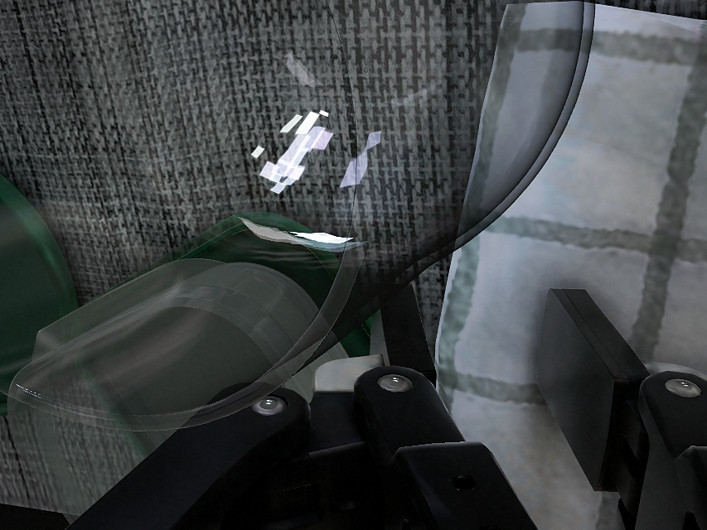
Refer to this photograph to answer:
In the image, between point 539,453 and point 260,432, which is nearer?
point 260,432

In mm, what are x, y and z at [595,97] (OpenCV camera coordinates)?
(44, -31, 160)

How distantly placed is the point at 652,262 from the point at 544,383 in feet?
0.102

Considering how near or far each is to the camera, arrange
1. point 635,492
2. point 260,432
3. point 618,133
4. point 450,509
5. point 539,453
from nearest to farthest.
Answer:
point 450,509, point 260,432, point 635,492, point 618,133, point 539,453

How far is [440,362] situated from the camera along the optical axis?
0.624 ft

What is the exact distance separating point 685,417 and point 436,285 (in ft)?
0.284

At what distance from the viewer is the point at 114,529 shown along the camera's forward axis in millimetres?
93

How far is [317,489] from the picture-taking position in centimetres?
12.2

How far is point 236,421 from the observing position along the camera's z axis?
114 mm

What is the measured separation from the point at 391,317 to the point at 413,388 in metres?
0.029

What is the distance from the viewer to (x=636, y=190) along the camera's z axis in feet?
0.538

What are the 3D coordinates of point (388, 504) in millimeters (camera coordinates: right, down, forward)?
(4, 29, 107)

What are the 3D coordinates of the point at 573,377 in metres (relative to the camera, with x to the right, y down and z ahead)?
(0.039, 0.020, 0.154)

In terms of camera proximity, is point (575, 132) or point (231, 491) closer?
point (231, 491)

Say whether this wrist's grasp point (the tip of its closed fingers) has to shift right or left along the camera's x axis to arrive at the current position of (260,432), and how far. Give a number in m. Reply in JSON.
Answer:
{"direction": "left", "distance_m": 0.036}

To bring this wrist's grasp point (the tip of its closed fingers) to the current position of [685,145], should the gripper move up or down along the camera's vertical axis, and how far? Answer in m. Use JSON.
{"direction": "up", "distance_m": 0.035}

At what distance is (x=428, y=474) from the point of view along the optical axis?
9.8 cm

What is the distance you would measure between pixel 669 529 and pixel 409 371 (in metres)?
0.041

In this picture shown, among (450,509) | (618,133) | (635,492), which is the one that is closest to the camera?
(450,509)

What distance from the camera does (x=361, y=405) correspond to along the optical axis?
120 millimetres

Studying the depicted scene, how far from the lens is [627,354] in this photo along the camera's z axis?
143 mm

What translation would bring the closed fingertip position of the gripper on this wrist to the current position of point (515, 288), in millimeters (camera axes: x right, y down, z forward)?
(9, -8, 4)

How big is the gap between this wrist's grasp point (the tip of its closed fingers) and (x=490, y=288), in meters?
0.011

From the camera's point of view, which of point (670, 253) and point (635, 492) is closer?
point (635, 492)

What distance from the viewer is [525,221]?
6.77 inches

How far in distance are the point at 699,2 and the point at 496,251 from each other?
5.9 centimetres
